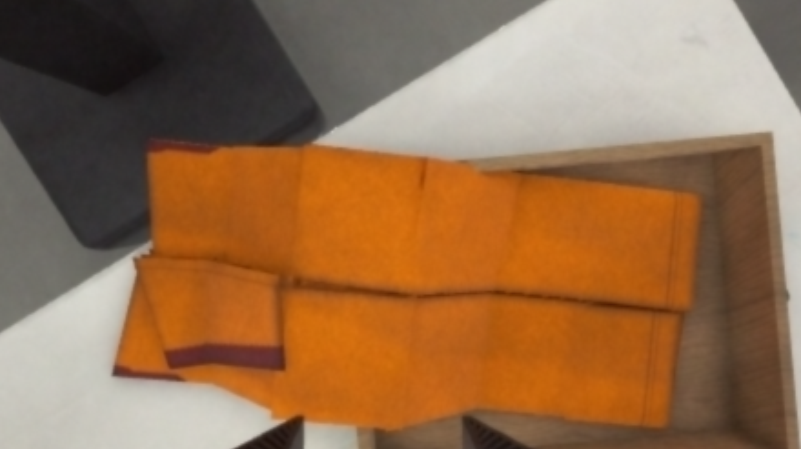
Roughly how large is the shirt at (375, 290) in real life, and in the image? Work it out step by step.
True size ≈ 37.8 cm
Endpoints: (133, 263), (682, 325)
Size in the image = √((682 - 133)² + (325 - 263)²) = 552 px
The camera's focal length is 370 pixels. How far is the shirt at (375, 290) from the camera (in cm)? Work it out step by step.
Distance = focal length × true size / size in the image = 370 × 37.8 / 552 = 25.3 cm
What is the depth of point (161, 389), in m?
0.267
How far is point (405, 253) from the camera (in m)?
0.217
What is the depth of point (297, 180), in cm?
22.8
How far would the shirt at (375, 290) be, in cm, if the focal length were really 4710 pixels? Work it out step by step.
Distance = focal length × true size / size in the image = 4710 × 37.8 / 552 = 322.5 cm
